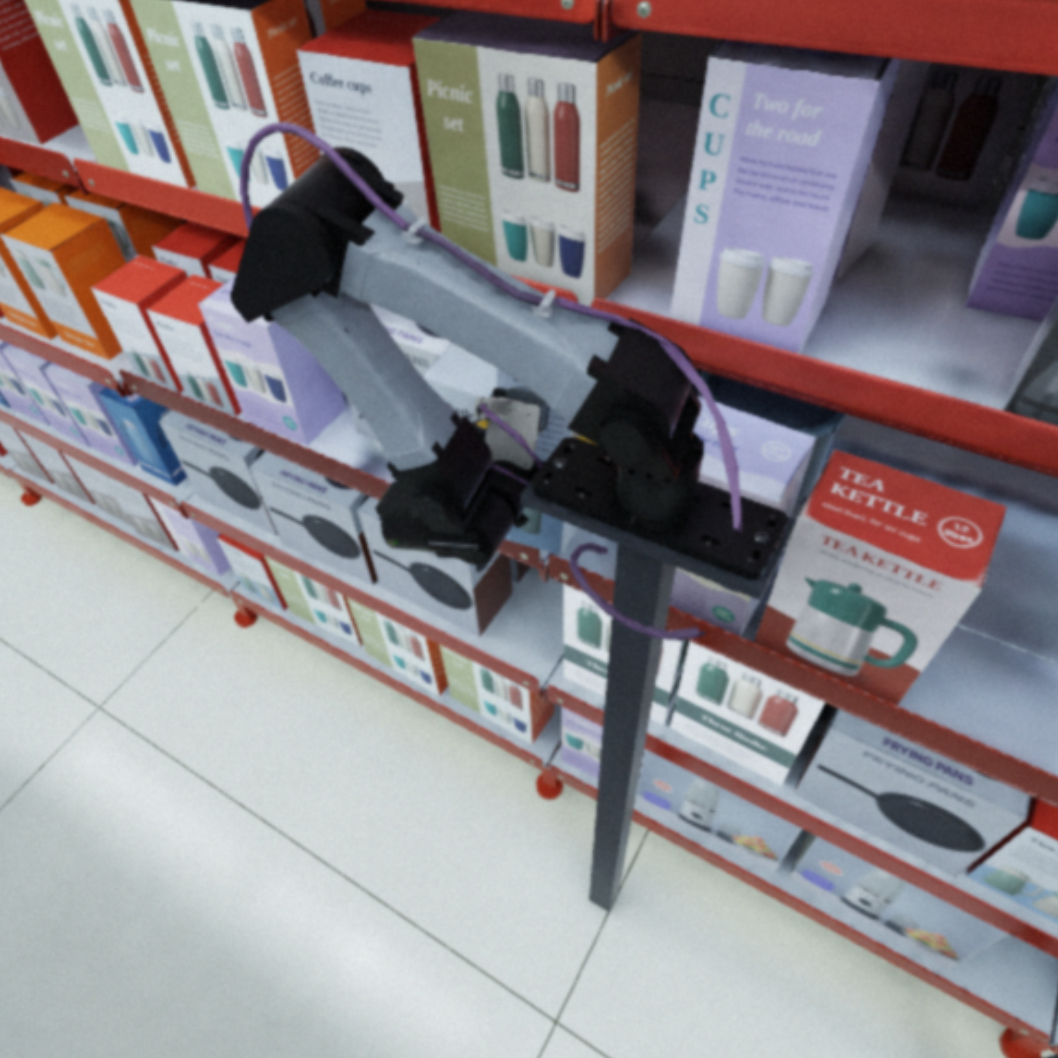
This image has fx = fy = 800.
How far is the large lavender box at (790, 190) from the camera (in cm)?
72.9
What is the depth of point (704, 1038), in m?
1.35
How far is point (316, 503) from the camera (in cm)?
135.7
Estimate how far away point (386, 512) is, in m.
0.80
